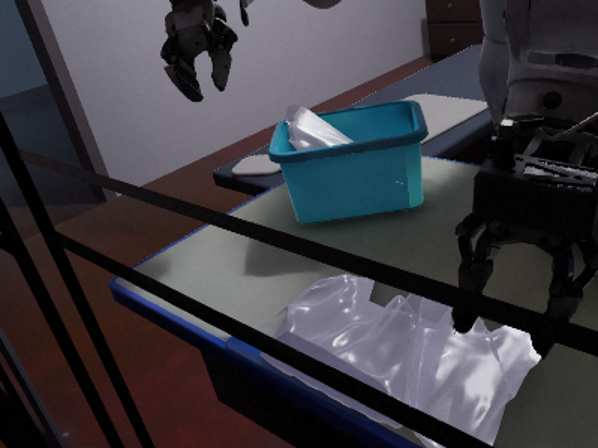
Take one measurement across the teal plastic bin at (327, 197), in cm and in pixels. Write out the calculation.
Actual span ≈ 16.6 cm
Edges: (283, 173), (420, 152)
Span in the image = √((420 − 283)² + (173 − 152)²) = 139 px
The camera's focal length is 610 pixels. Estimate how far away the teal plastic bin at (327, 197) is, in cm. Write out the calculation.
Depth = focal length × actual span ÷ span in the image = 610 × 16.6 ÷ 139 = 72.8 cm
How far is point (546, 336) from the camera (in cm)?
27.5
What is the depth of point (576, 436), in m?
0.43
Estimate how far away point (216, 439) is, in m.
1.52
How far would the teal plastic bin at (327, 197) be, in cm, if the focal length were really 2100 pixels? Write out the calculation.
Depth = focal length × actual span ÷ span in the image = 2100 × 16.6 ÷ 139 = 250.8 cm
